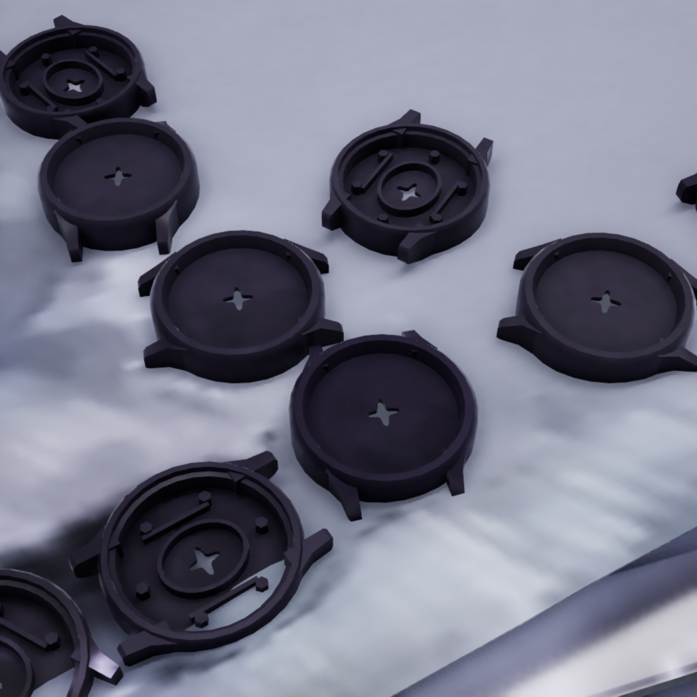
How far is the watch case near <183, 294> from me, looking through this camera?
1. 12.5 inches 2. 6.6 inches
-> 1
Looking at the watch case near <183, 294>, how wide is it?
1. 0.5 inches 2. 0.9 inches 3. 1.9 inches
-> 3
